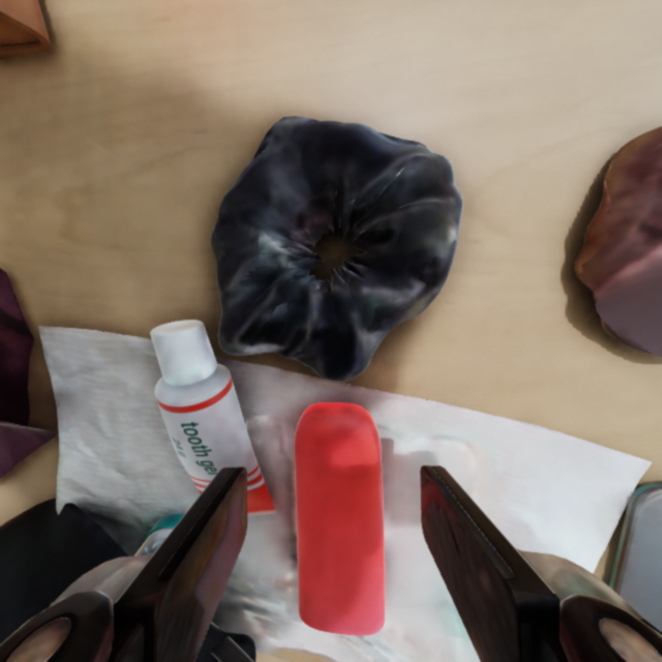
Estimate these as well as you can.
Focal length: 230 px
<question>depth from camera for the spot at pixel (x=207, y=643)
I need it in inches. Number only.</question>
<answer>4.0</answer>
<question>Please compare the spot at pixel (x=519, y=481) and the dark scrunchie at pixel (x=330, y=323) and say which is nearer to the camera.</question>
<answer>dark scrunchie at pixel (x=330, y=323)</answer>
<question>Estimate depth: the red case at pixel (x=340, y=508). I need it in inches. Number only.</question>
<answer>3.6</answer>
<question>Estimate the distance between the camera and the spot at pixel (x=489, y=440). I need it in inches. Number only.</question>
<answer>4.2</answer>
<question>what is distance of the spot at pixel (x=38, y=587) to the camera
I need it in inches. Number only.</question>
<answer>4.0</answer>
<question>What distance separates the spot at pixel (x=465, y=484) from the camera? I need it in inches. Number only.</question>
<answer>4.4</answer>
